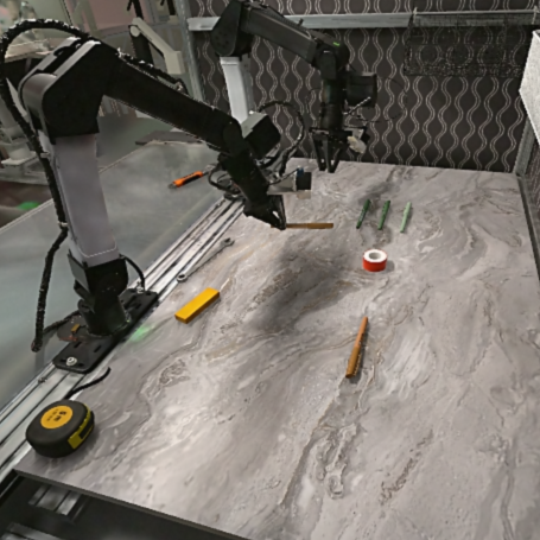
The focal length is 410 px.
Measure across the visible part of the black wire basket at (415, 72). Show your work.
Actual span ≈ 22.8 cm
Opposite edges: (405, 45), (505, 45)
Span in pixels = 505 - 405 = 100 px
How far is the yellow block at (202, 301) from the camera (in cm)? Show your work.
Actual span ≈ 9.0 cm
Opposite edges: (179, 320), (216, 290)
Span in pixels = sqrt((216 - 179)^2 + (320 - 290)^2) = 48 px
Distance from the camera = focal length * actual span / span in pixels = 410 * 9.0 / 48 = 76.9 cm
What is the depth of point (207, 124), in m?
0.677
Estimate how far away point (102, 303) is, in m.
0.658
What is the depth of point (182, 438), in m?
0.559
